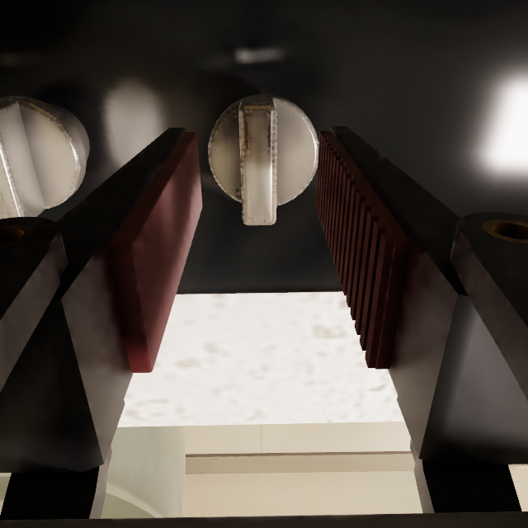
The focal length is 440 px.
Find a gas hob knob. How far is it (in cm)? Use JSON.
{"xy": [268, 169], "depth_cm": 14.6}
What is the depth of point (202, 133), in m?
0.18
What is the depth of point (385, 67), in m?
0.17
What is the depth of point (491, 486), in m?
0.05
